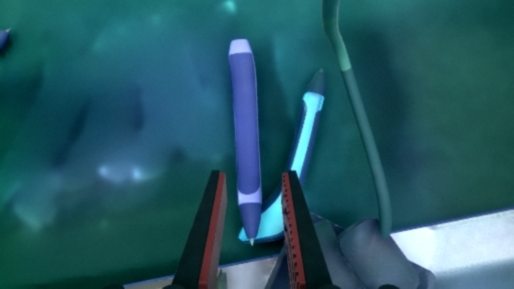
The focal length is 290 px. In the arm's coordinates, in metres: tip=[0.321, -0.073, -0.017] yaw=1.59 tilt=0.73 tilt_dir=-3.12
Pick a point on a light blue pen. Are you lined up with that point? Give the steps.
Light blue pen: pixel (312, 91)
Going straight down, the gripper lands at: (255, 195)
Error right in the image: about 0.053 m
Error up in the image: about 0.095 m
Image right, in the arm's axes = (cos(yaw), sin(yaw)) = (cos(1.59), sin(1.59)) = (-0.019, 1.000)
Image up, in the arm's axes = (-sin(yaw), cos(yaw)) = (-1.000, -0.019)
Move = error right * image right + error up * image up = 0.053 * (-0.019, 1.000) + 0.095 * (-1.000, -0.019) = (-0.096, 0.051) m
Goal = tip + move = (0.321, -0.073) + (-0.096, 0.051) = (0.225, -0.022) m
Distance to move = sqrt((-0.096)^2 + 0.051^2) = 0.109 m
Lined up (within 0.02 m)? 0.109 >= 0.02, so no
